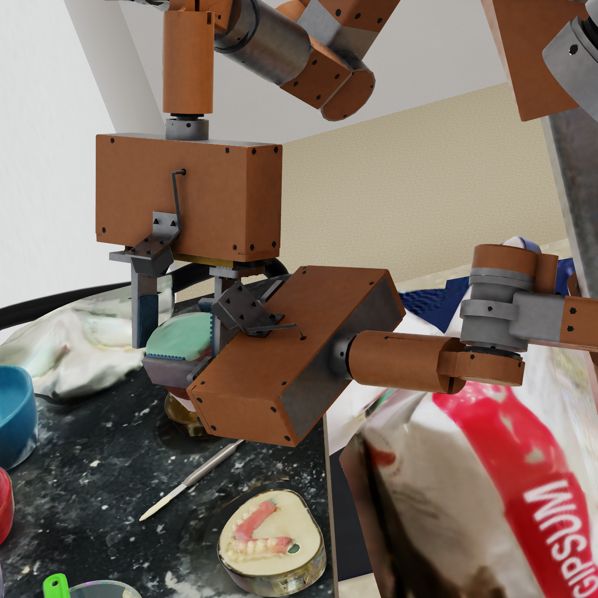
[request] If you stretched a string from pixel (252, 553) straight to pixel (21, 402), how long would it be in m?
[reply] 0.38
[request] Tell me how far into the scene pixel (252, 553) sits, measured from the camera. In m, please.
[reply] 1.28
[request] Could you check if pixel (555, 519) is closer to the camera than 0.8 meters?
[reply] No
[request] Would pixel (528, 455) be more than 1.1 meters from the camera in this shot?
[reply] Yes
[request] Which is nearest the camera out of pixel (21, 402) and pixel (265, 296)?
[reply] pixel (265, 296)
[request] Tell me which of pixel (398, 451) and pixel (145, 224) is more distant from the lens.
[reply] pixel (398, 451)
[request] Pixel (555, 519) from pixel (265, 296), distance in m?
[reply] 0.74
